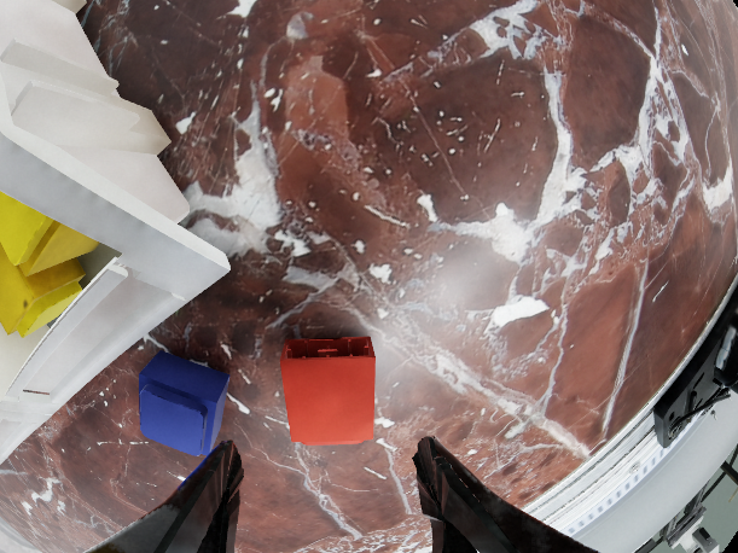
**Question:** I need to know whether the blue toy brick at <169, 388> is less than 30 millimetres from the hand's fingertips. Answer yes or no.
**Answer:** no

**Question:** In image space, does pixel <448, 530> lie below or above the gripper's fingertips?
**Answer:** below

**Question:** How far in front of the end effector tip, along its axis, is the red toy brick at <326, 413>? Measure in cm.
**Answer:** 2.3 centimetres

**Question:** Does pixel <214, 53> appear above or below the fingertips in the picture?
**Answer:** above

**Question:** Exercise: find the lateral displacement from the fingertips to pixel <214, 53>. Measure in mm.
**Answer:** left: 37 millimetres

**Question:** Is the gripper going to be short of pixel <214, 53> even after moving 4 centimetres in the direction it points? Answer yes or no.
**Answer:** yes

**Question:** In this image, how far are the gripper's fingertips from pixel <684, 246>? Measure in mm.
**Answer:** 218 millimetres

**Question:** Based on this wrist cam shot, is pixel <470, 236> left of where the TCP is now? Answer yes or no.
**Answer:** no

